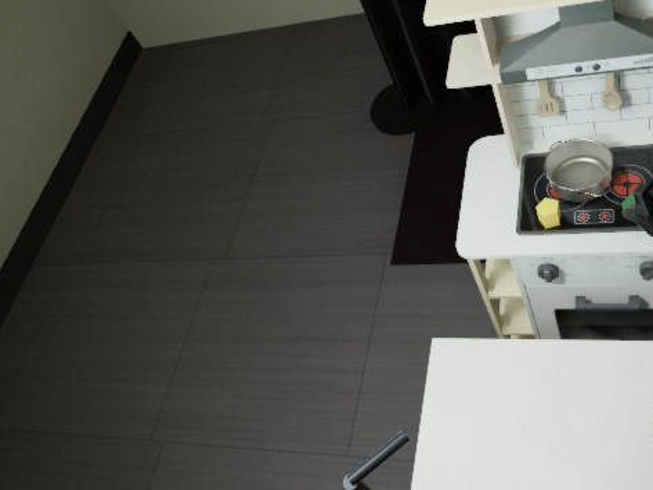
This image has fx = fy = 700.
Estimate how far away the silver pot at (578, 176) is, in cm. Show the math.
True size ~ 12.7 cm
Edge pixels: (543, 170), (611, 170)
Size in pixels = 611 - 543 = 68 px
Distance = focal length * true size / size in pixels = 700 * 12.7 / 68 = 130.7 cm
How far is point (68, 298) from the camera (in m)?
2.369
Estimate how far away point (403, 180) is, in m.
2.195
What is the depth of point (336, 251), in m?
2.117
